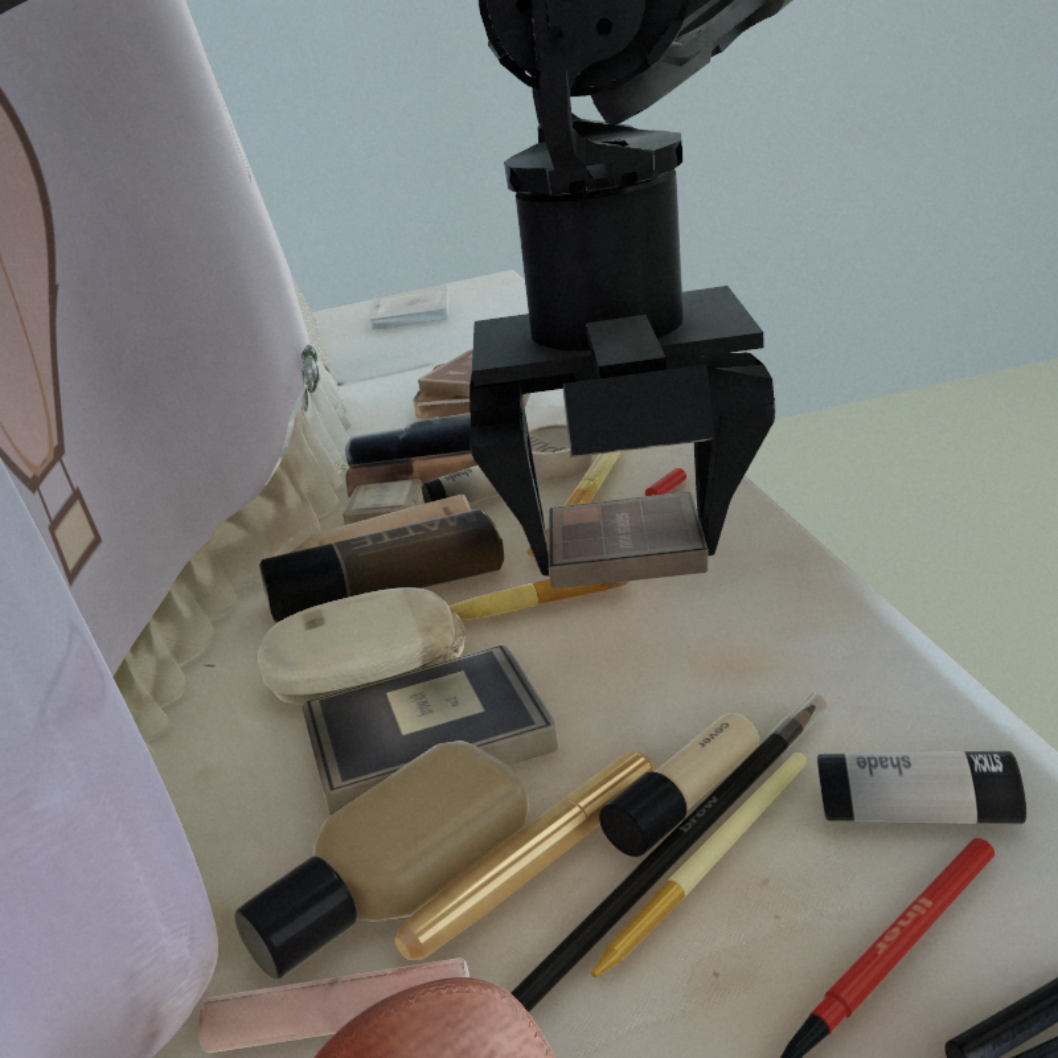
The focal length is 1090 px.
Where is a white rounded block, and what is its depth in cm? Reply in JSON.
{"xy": [335, 642], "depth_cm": 48.8}
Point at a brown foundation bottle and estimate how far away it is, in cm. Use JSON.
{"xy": [455, 546], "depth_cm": 56.6}
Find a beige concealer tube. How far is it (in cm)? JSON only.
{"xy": [626, 819], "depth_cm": 37.4}
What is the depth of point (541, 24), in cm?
34.1
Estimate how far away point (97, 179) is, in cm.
52.6
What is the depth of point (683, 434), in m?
0.33
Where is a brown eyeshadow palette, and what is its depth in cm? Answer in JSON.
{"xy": [607, 554], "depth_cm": 44.5}
